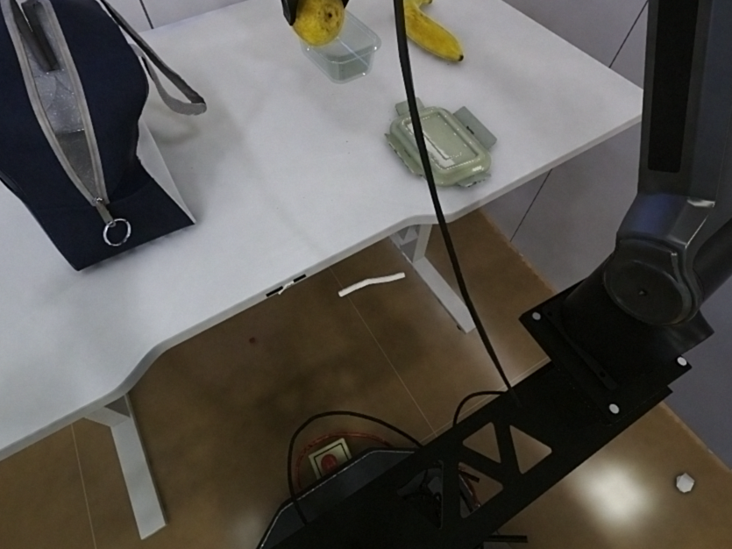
Estimate how far from the lens the yellow fruit at (323,10) is. Report lengths in cm. No need to be exact. -> 51 centimeters
Depth reading at the dark blue lunch bag at (38,116) (cm)? No need to be exact. -> 30 centimeters
I'd like to know how much farther the spot at pixel (404,422) is than the spot at pixel (145,263) from where the camera is. Report lengths in cm. No need to be exact. -> 66 centimeters
Distance of the yellow banana at (429,39) from the lens (cm)? No need to be exact. -> 63 centimeters
Estimate the camera's range to the spot at pixel (595,238). Report lengths in cm. No need to be exact. -> 107 centimeters
